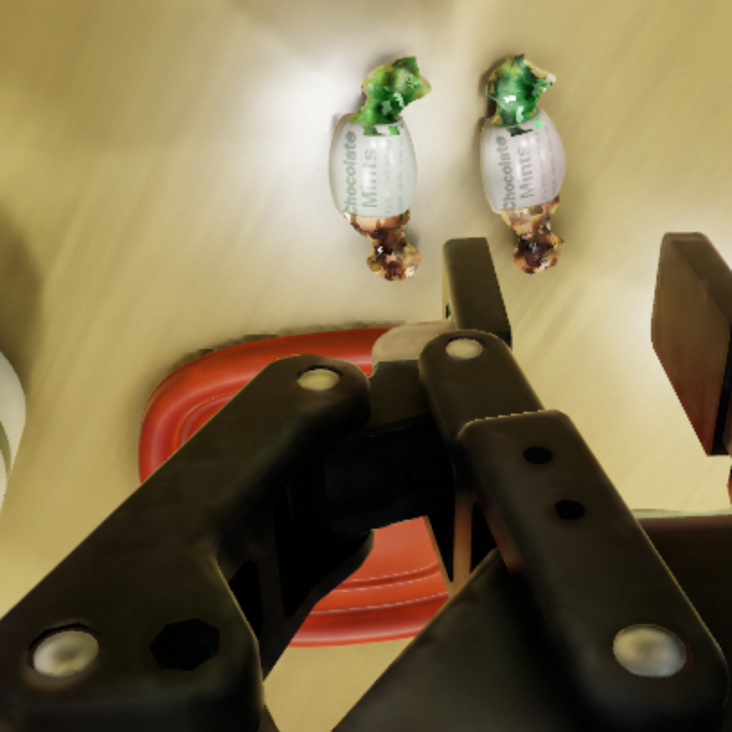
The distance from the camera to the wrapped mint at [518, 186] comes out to 234 millimetres.
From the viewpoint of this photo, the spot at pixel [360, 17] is 227 millimetres away.
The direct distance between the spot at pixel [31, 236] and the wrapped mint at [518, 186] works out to 123 millimetres.
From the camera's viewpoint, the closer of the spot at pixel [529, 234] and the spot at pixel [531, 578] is the spot at pixel [531, 578].
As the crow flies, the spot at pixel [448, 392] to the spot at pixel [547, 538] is 33 millimetres.
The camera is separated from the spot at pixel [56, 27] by 228 millimetres.
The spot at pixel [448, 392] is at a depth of 116 millimetres.
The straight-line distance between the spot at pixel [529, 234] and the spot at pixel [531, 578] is 172 millimetres.
